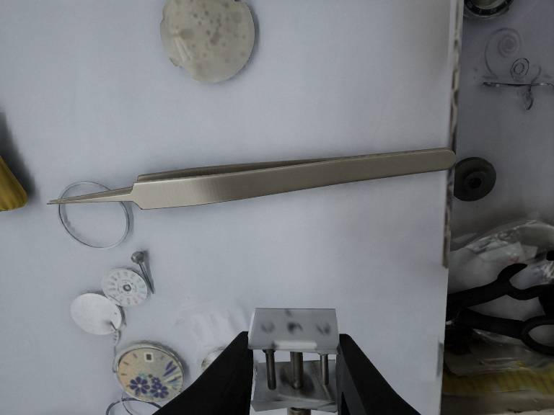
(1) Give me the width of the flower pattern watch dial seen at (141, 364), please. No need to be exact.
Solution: It's about 3 cm across.
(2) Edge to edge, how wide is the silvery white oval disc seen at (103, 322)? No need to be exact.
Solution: About 2 cm, judging by the image.
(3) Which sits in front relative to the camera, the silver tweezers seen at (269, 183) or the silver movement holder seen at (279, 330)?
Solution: The silver movement holder, I think.
